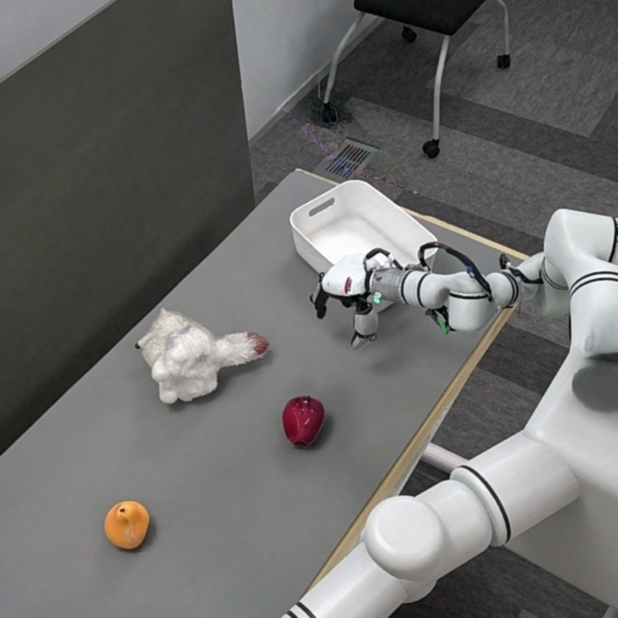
Query: distance from camera to the yellow-orange pear at (121, 522)? Round it.
Result: 1.3 m.
Query: distance from camera to the white plush toy at (175, 360)? Round it.
Result: 1.4 m.
Query: distance from camera to the office chair at (450, 21)? Round it.
Result: 3.0 m.
Query: distance from camera to the red apple at (301, 422)? Round it.
Result: 1.4 m.
